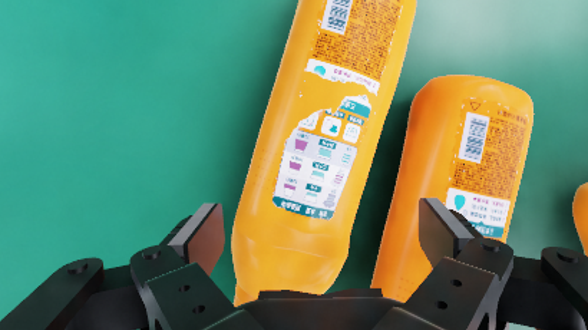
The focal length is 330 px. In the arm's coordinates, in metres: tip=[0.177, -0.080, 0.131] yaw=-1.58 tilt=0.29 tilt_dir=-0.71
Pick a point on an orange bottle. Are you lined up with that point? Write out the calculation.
Orange bottle: pixel (287, 181)
Where the gripper would land: (302, 195)
Error right in the picture ~ -0.009 m
Error up in the picture ~ 0.009 m
Picture right, in the arm's axes = (cos(yaw), sin(yaw)) = (cos(-1.58), sin(-1.58)) = (-0.009, -1.000)
Picture up, in the arm's axes = (-sin(yaw), cos(yaw)) = (1.000, -0.009)
Move = error right * picture right + error up * picture up = -0.009 * (-0.009, -1.000) + 0.009 * (1.000, -0.009) = (0.009, 0.009) m
Goal = tip + move = (0.177, -0.080) + (0.009, 0.009) = (0.186, -0.071) m
Length of the move = sqrt(0.009**2 + 0.009**2) = 0.013 m
Lined up (within 0.02 m)? 0.013 < 0.02, so yes
